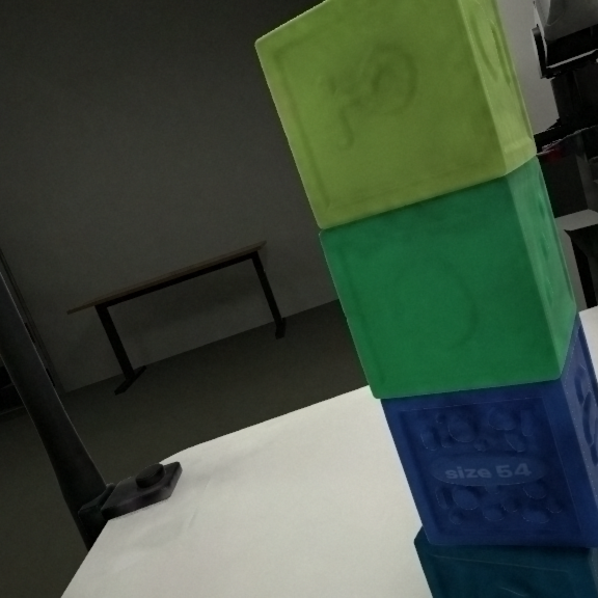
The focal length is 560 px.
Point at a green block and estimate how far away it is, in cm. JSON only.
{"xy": [450, 306], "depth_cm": 14.7}
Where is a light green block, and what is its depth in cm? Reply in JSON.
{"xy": [435, 71], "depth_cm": 13.1}
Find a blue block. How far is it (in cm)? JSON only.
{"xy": [470, 493], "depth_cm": 16.6}
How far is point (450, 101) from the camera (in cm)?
13.2
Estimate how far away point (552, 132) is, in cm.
67.8
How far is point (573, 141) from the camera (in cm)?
53.5
